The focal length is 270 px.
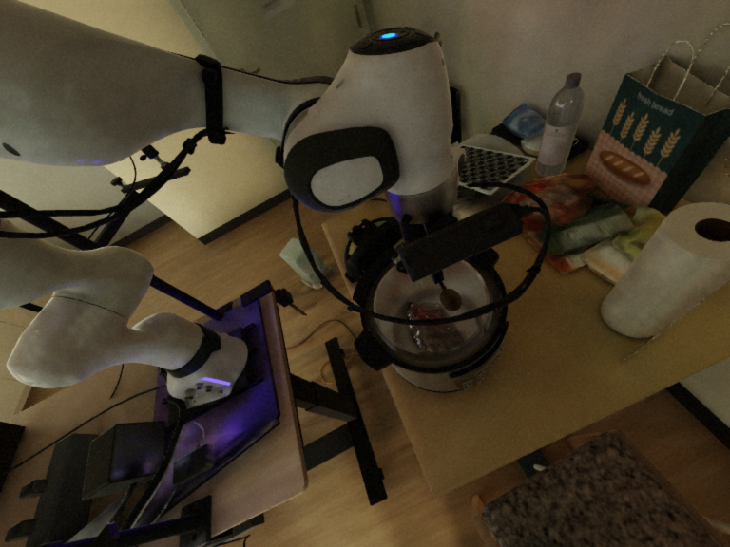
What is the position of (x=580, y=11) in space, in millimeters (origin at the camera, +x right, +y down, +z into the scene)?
(558, -678, 710)

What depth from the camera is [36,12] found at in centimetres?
18.6

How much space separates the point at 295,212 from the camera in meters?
0.347

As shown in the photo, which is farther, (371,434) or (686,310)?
(371,434)

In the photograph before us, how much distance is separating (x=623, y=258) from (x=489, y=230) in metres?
0.565

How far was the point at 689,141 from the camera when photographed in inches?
20.82

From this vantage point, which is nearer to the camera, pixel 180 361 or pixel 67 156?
pixel 67 156

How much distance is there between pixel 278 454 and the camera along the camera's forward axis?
0.623m

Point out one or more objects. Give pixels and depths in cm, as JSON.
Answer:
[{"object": "white paper towel roll", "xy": [675, 283], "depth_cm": 42.0}, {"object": "green packet", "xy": [562, 238], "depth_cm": 71.3}, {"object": "utensil", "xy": [448, 298], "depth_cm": 47.0}]

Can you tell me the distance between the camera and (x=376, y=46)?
0.212m

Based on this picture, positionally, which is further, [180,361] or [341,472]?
[341,472]

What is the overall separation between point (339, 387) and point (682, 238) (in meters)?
1.329

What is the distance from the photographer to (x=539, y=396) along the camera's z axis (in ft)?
1.885

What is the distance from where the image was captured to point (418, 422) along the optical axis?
62.0cm

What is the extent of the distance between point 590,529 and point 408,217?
32.93 inches

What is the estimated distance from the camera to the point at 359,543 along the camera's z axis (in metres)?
1.115

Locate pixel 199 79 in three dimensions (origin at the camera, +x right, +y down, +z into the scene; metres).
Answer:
(-0.166, -0.194, 0.274)

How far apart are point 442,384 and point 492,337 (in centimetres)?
14.7
